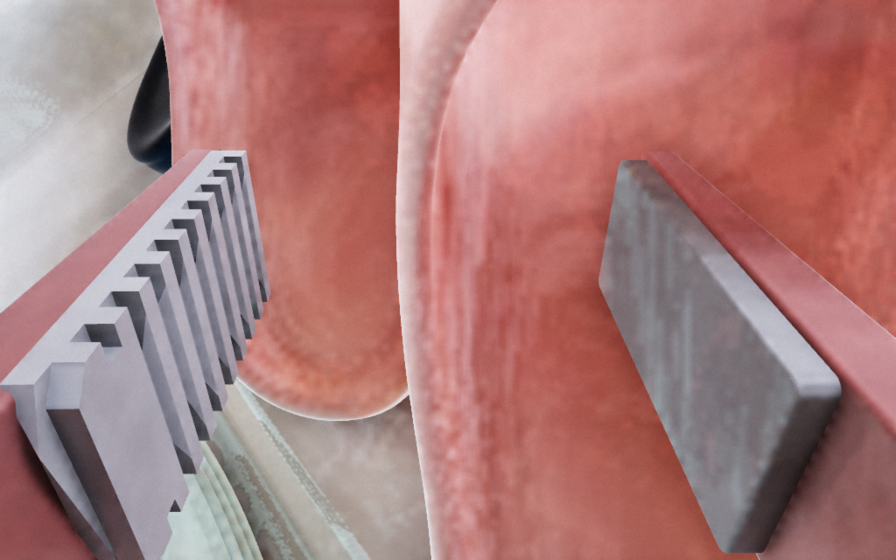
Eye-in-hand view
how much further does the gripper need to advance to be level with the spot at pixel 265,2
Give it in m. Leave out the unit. 0.124
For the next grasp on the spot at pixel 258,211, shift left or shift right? left
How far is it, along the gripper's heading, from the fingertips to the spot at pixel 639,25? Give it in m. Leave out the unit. 0.056
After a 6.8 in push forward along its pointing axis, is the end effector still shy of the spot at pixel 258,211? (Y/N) N
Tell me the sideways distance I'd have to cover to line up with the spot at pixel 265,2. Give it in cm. left by 4.9
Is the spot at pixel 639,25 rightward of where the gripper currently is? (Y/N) Y
